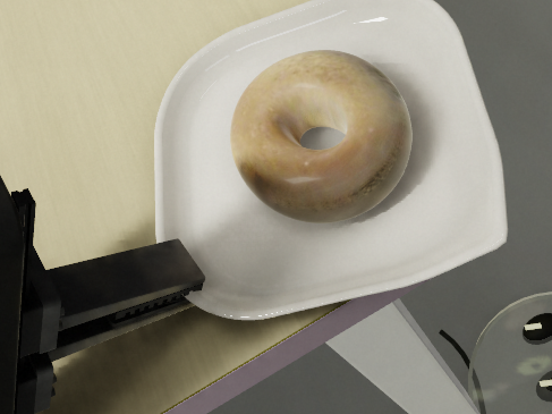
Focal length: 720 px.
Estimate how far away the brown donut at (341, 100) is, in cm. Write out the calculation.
Physical size ≈ 7.2 cm
Opposite edges: (236, 165), (406, 108)
Size in pixels = √((406 - 236)² + (165 - 108)²) = 179 px
Depth = focal length × physical size / size in pixels = 720 × 7.2 / 179 = 29.0 cm
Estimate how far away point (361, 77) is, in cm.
28.7
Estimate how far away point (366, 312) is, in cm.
30.0
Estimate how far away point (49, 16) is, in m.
0.455
